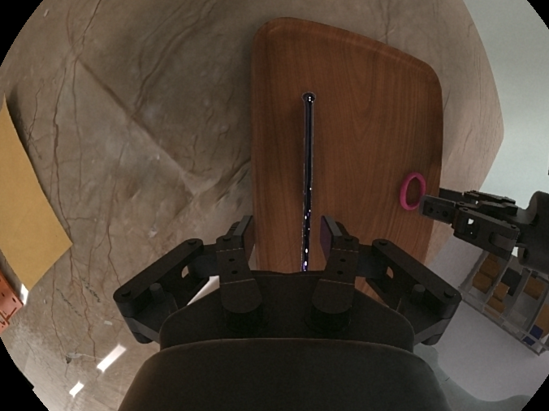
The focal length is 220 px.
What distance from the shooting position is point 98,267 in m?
0.159

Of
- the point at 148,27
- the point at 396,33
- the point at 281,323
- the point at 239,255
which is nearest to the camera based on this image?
the point at 281,323

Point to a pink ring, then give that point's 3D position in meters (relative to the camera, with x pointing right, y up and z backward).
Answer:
(404, 188), at (0.128, 0.017, -0.188)

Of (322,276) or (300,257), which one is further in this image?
(300,257)

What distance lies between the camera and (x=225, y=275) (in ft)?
0.245

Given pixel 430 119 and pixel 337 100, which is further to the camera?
pixel 430 119

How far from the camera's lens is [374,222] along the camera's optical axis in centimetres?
19.6

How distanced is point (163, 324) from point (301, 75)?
0.168m

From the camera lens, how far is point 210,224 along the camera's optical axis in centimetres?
18.0

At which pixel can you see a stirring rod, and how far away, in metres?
(309,117), 0.142 metres

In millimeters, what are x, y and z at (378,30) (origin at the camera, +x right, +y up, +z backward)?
(112, 193, -164)

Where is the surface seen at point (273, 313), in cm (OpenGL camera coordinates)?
(-0.1, -3.5, -6.4)

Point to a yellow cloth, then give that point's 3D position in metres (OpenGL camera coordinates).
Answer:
[44, 233], at (-0.233, -0.030, -0.130)

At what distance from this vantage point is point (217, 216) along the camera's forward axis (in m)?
0.180

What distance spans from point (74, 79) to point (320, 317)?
0.236 m

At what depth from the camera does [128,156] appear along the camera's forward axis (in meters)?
0.144

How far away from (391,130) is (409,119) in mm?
31

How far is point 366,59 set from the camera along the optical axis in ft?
0.488

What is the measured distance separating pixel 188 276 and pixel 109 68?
0.174 metres

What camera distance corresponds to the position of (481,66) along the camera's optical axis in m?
0.226
